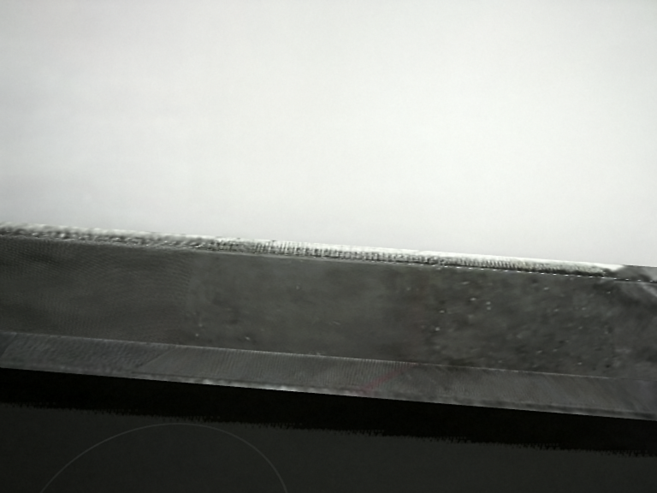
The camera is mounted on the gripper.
[request] How far into the scene is the spot at [577, 337], counting from the camera?
[reply] 54.5 centimeters
[request] The spot at [16, 432] — depth?
[reply] 49.0 centimeters
[request] How much distance separates the camera from the spot at [479, 256]?
[reply] 52.9 centimeters
[request] How far away does the spot at [474, 329] sit from the point where this was shot?
[reply] 54.7 centimeters
